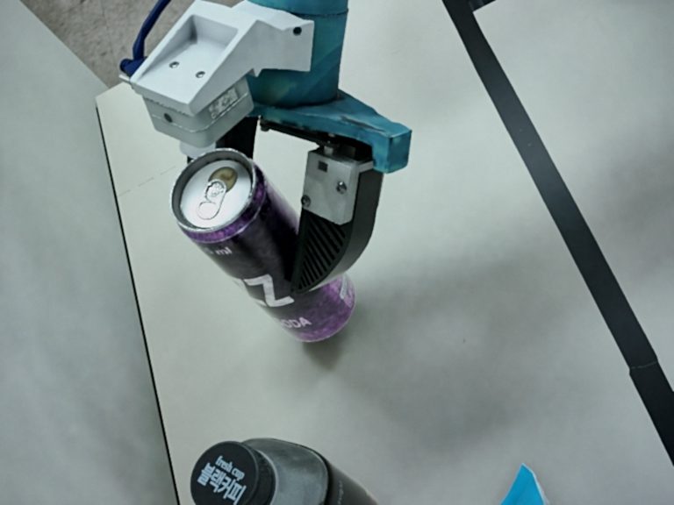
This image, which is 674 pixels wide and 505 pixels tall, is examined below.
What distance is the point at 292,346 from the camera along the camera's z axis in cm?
73.3

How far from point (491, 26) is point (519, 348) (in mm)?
254

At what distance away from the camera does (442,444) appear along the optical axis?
661mm

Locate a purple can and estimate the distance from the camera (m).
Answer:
(204,195), 0.594 m

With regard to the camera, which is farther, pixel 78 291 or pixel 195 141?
pixel 78 291

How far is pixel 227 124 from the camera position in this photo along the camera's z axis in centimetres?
54.7

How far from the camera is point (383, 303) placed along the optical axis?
0.720 m

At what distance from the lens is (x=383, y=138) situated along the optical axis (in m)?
0.560

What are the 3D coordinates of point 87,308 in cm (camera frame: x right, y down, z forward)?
(-16.9, 3.8, 72.2)

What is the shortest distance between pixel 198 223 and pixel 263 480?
151 mm

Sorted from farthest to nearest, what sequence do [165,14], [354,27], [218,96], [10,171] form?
[165,14] > [354,27] > [10,171] > [218,96]

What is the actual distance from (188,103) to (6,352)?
0.191 metres

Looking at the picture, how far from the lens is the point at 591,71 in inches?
28.94

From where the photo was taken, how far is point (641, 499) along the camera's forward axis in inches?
23.70

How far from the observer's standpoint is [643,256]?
663 mm

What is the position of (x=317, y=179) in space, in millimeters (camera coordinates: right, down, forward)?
(-11, -40, 587)

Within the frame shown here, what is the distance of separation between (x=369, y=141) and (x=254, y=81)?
7.4cm

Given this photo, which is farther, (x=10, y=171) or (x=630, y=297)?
(x=10, y=171)
